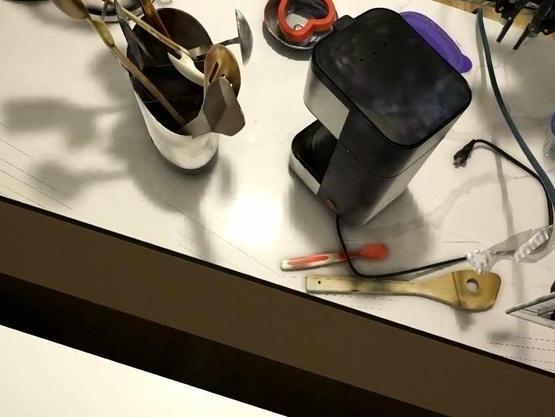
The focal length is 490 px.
depth reading for the coffee machine at 368,123	53.8 centimeters
depth of the point at 122,326	155.3 centimeters
lens-to-wooden utensil at 457,288 distance	72.9 centimeters
farther one between the point at 373,273 and the point at 409,72	the point at 373,273
measured distance the coffee machine at 368,123 to the point at 409,72	8.8 centimeters
direct distance the point at 122,326–the point at 373,273	106.5 centimeters
dist the wooden utensil at 457,288 to the point at 255,267	30.4 centimeters
camera depth of the point at 518,80	90.4 centimeters
